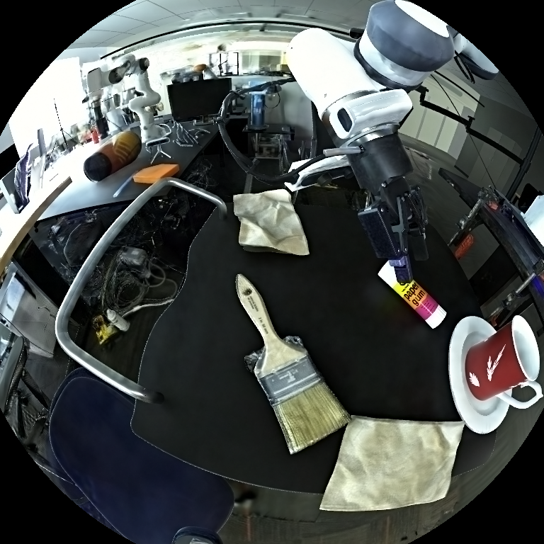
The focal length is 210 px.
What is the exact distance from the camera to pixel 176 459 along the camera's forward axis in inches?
9.42

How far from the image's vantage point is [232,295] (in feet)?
0.825

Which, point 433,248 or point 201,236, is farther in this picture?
point 433,248

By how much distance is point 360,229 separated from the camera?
350mm

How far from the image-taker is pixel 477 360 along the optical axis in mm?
166

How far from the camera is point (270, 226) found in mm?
326

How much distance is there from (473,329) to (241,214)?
433mm

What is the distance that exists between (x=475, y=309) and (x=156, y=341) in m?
0.507

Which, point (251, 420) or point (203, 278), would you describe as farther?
point (203, 278)

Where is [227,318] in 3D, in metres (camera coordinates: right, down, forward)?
(-0.051, 0.053, 0.231)

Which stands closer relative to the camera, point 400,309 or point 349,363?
point 349,363

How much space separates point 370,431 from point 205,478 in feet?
0.998

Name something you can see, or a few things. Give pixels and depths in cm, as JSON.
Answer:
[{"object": "white plate", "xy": [463, 336], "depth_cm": 20.7}, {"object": "beige rectangular sheet", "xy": [391, 454], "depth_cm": 13.0}, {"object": "paint brush", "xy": [297, 412], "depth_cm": 15.9}, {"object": "rounded cylinder", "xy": [129, 149], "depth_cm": 82.7}, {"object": "glue stick", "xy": [422, 303], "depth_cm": 22.7}]

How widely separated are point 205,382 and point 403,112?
32.4 centimetres

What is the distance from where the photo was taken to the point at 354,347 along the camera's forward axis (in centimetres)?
21.6

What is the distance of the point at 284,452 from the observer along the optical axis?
0.144 meters

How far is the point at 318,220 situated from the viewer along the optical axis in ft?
1.168

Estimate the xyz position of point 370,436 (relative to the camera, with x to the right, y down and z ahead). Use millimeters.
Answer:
(98, 164, 147)
